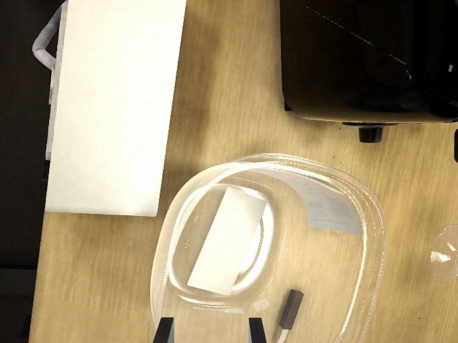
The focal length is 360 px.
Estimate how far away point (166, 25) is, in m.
0.250
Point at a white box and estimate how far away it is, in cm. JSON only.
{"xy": [126, 165], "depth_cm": 25.1}
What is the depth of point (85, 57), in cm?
23.3
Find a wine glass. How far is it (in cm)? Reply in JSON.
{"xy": [445, 243], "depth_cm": 46.3}
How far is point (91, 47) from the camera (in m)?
0.233
